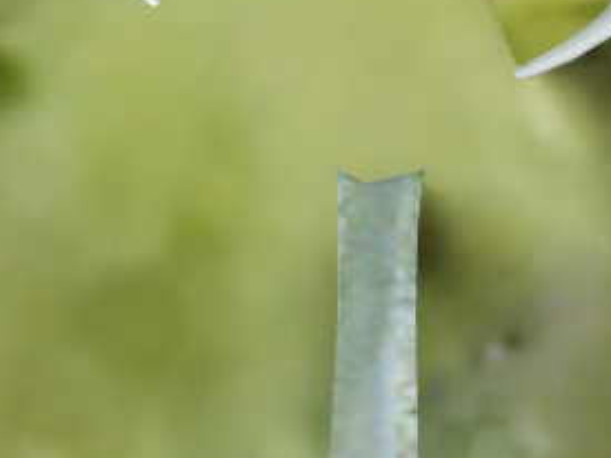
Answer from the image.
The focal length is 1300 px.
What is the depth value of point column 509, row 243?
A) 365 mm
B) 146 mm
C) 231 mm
B
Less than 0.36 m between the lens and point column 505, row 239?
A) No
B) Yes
B
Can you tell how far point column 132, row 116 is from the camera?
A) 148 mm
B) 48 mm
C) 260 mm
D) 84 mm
A
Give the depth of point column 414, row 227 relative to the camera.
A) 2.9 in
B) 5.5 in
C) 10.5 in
B
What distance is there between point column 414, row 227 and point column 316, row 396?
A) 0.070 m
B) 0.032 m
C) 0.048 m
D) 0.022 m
D
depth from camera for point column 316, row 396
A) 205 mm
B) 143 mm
B
